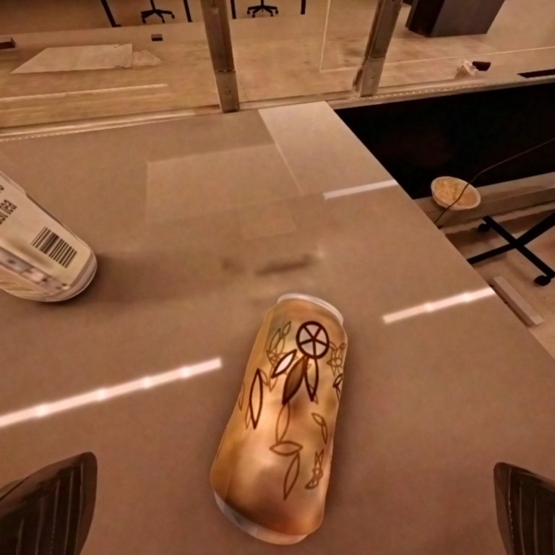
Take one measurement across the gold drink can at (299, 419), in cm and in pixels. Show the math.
Actual size ≈ 5.7 cm
Edges: (234, 410), (335, 425)
Size in pixels = √((335 − 234)² + (425 − 410)²) = 102 px
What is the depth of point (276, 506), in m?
0.09
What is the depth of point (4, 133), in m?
0.51
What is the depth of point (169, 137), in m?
0.37
